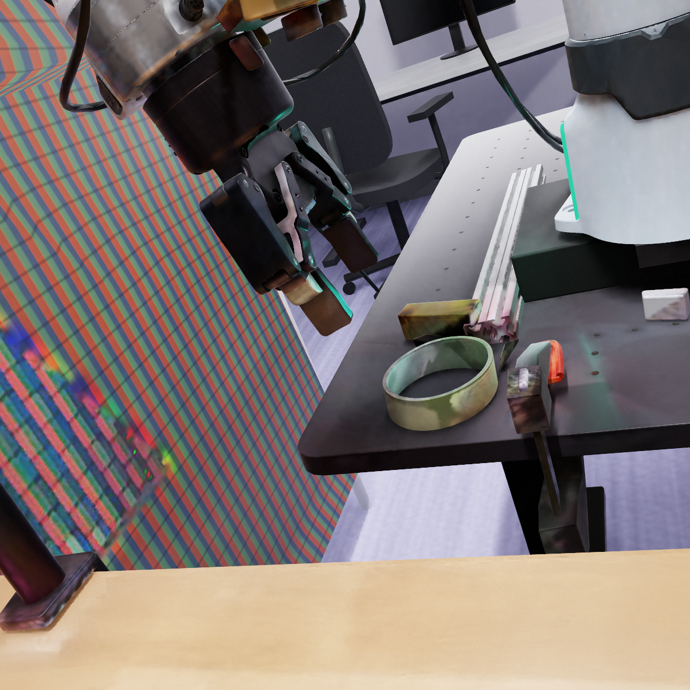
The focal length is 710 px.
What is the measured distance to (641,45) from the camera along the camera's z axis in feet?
1.46

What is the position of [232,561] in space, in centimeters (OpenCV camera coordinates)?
(-19.2, 37.1, 121.5)

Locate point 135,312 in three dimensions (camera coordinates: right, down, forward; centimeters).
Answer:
(-33.0, -5.1, 111.8)

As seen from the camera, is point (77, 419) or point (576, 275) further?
point (77, 419)

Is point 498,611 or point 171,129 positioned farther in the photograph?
point 171,129

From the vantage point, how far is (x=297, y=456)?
1474mm

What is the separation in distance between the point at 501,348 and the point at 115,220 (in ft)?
2.53

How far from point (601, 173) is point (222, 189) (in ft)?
0.96

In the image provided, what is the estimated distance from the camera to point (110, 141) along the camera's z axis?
1143 mm

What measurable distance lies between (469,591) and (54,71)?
1.03 meters

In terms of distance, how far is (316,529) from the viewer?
1.47m

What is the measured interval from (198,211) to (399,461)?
3.130ft

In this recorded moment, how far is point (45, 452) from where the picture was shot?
36.05 inches

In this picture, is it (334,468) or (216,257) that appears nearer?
(334,468)

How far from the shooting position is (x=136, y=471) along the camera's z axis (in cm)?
105.3

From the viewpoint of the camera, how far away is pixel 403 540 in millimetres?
1659

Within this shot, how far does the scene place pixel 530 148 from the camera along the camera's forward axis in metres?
1.03
